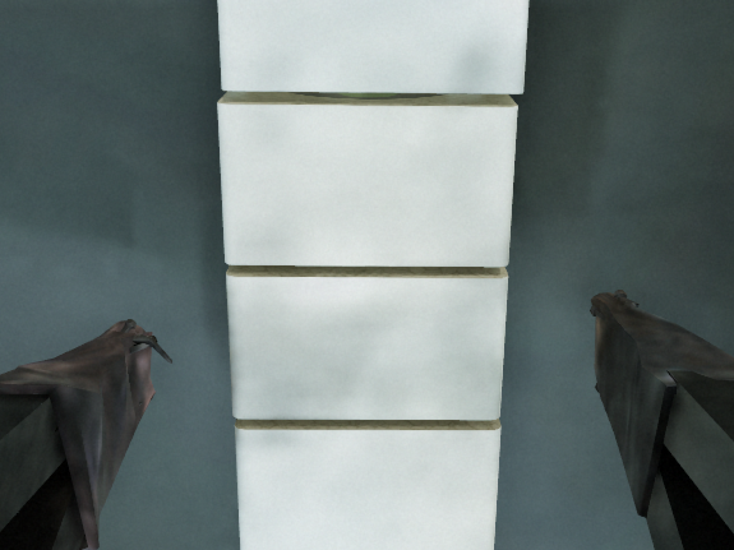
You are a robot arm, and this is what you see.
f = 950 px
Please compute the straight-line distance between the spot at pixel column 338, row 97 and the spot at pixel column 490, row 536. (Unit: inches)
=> 2.7 in
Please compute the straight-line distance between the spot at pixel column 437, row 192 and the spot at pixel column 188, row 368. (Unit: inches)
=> 2.8 in
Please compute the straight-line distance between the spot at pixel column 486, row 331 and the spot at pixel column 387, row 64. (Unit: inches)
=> 1.5 in
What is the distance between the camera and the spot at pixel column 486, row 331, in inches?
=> Roughly 5.1 in.
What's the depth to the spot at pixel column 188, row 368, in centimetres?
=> It's roughly 17.3 cm from the lens.
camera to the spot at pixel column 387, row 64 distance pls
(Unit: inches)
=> That's 4.6 in.
